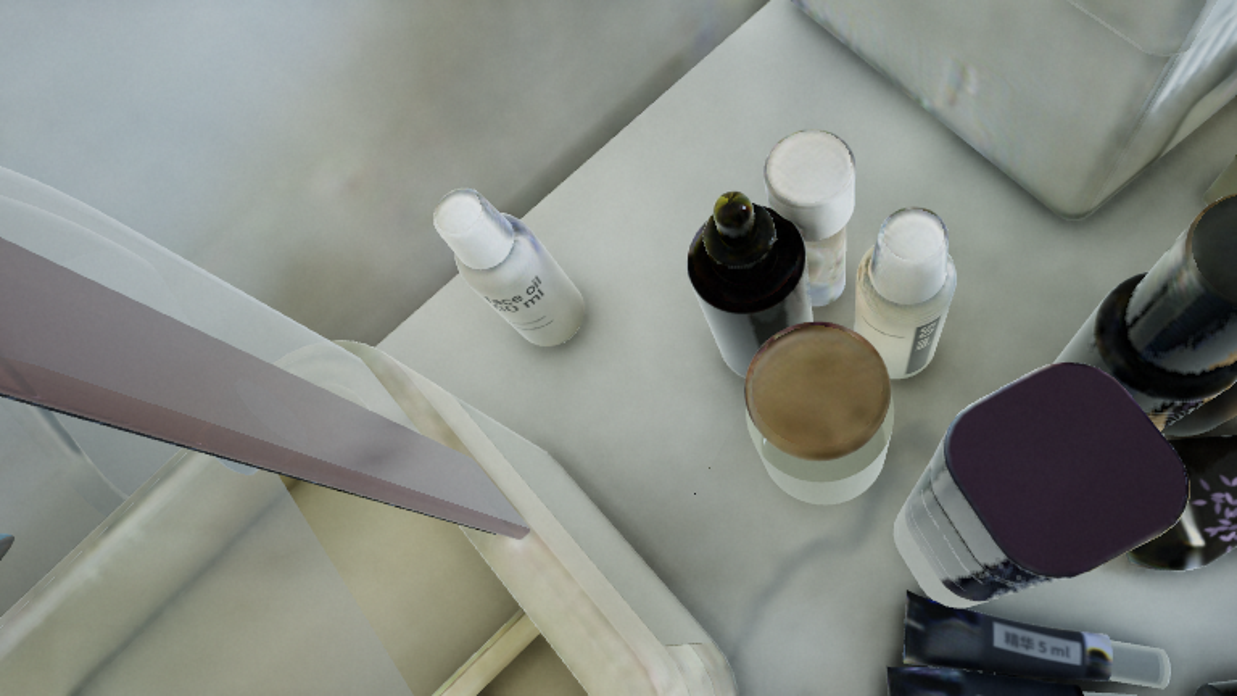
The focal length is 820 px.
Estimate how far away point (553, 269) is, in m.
0.353
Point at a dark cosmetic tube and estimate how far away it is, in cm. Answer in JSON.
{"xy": [1038, 656], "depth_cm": 29.2}
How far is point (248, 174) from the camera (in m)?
0.319
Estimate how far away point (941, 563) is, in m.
0.247
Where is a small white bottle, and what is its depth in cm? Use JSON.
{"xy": [554, 306], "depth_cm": 36.3}
